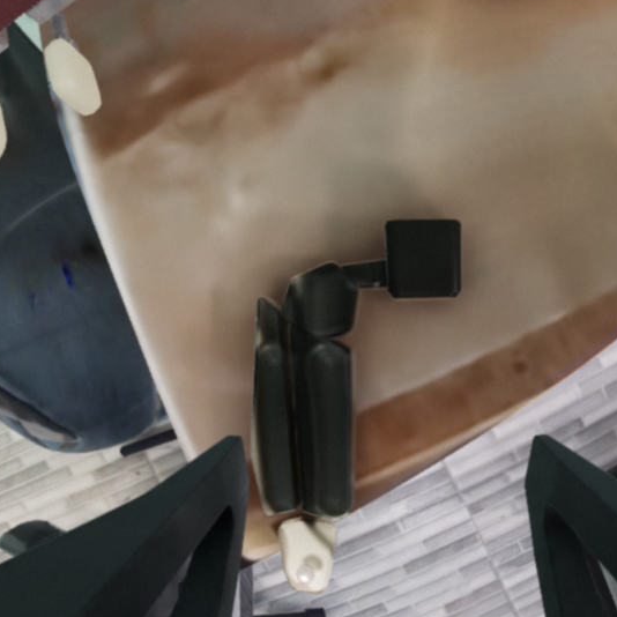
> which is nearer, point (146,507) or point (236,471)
point (146,507)
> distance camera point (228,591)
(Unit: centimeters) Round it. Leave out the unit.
10
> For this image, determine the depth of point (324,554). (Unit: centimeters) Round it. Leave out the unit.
16
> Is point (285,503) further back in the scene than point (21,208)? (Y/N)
N
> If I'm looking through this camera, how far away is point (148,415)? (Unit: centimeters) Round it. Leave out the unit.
78
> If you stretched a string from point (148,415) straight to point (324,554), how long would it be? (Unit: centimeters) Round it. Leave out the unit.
66
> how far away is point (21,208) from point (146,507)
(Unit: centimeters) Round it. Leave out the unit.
45
